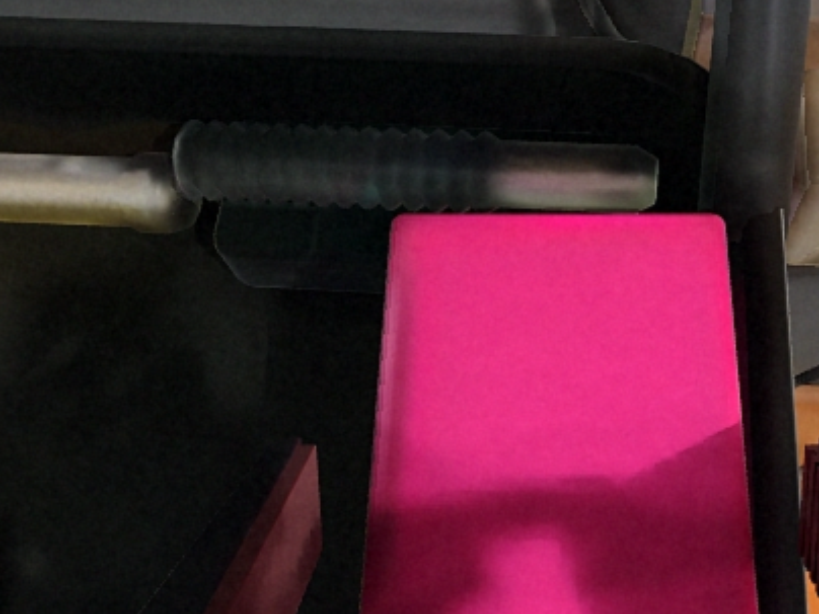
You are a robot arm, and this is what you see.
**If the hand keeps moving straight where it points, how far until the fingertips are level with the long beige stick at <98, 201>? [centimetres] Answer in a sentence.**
In the gripper's forward direction, the gap from the tips to the long beige stick at <98, 201> measures 7.9 cm.

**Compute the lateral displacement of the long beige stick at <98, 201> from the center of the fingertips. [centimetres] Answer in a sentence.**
To be in line with the long beige stick at <98, 201>, the fingertips should slide 12.1 cm to the left.

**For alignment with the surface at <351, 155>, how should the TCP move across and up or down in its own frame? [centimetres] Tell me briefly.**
Go 5.2 cm to the left and 4.9 cm up.

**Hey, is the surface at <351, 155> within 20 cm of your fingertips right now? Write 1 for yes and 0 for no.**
1

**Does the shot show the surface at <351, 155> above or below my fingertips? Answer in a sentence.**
In the shot, the surface at <351, 155> is above the fingertips.

